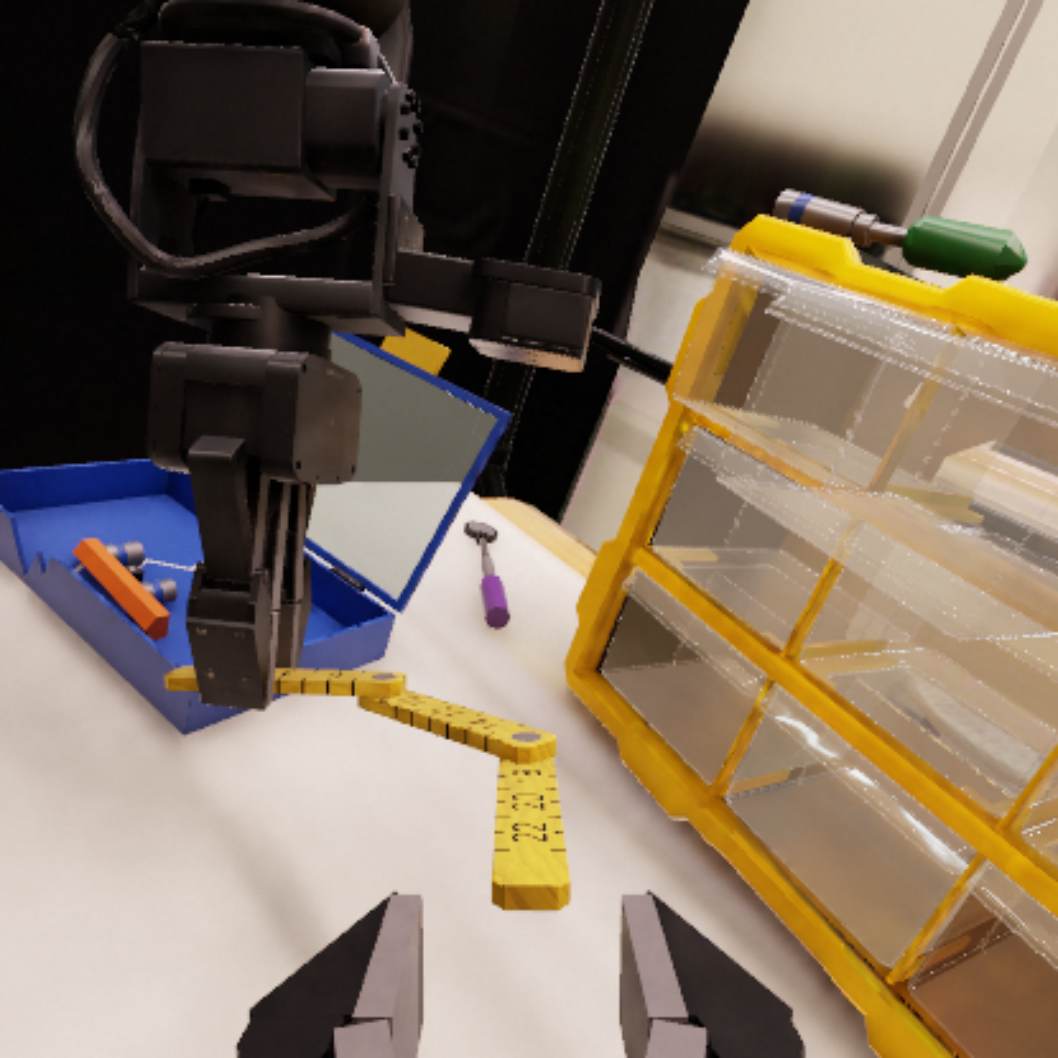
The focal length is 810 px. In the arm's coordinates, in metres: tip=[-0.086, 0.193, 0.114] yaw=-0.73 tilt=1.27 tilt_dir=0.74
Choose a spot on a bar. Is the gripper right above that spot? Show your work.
Bar: pixel (126, 587)
Going straight down, the gripper lands: below the image
Error right in the image ≈ -0.199 m
Error up in the image ≈ 0.309 m
Image right, in the arm's axes = (cos(yaw), sin(yaw)) = (cos(-0.73), sin(-0.73)) = (0.745, -0.667)
Image up, in the arm's axes = (-sin(yaw), cos(yaw)) = (0.667, 0.745)
Move = error right * image right + error up * image up = -0.199 * (0.745, -0.667) + 0.309 * (0.667, 0.745) = (0.058, 0.363) m
New position = tip + move = (-0.086, 0.193) + (0.058, 0.363) = (-0.028, 0.556) m
Length of the move = sqrt(0.058^2 + 0.363^2) = 0.368 m
Lined up (within 0.02 m)? 0.368 >= 0.02, so no
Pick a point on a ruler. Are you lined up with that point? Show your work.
Ruler: pixel (529, 806)
Going straight down, the gripper lands: below the image
Error right in the image ≈ 0.007 m
Error up in the image ≈ 0.063 m
Image right, in the arm's axes = (cos(yaw), sin(yaw)) = (cos(-0.73), sin(-0.73)) = (0.745, -0.667)
Image up, in the arm's axes = (-sin(yaw), cos(yaw)) = (0.667, 0.745)
Move = error right * image right + error up * image up = 0.007 * (0.745, -0.667) + 0.063 * (0.667, 0.745) = (0.047, 0.042) m
New position = tip + move = (-0.086, 0.193) + (0.047, 0.042) = (-0.039, 0.235) m
Length of the move = sqrt(0.047^2 + 0.042^2) = 0.063 m
Lined up (within 0.02 m)? 0.063 >= 0.02, so no
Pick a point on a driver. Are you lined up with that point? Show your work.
Driver: pixel (957, 256)
Going straight down, the gripper lands: below the image
Error right in the image ≈ 0.167 m
Error up in the image ≈ 0.299 m
Image right, in the arm's axes = (cos(yaw), sin(yaw)) = (cos(-0.73), sin(-0.73)) = (0.745, -0.667)
Image up, in the arm's axes = (-sin(yaw), cos(yaw)) = (0.667, 0.745)
Move = error right * image right + error up * image up = 0.167 * (0.745, -0.667) + 0.299 * (0.667, 0.745) = (0.324, 0.111) m
New position = tip + move = (-0.086, 0.193) + (0.324, 0.111) = (0.238, 0.304) m
Length of the move = sqrt(0.324^2 + 0.111^2) = 0.342 m
Lined up (within 0.02 m)? 0.342 >= 0.02, so no
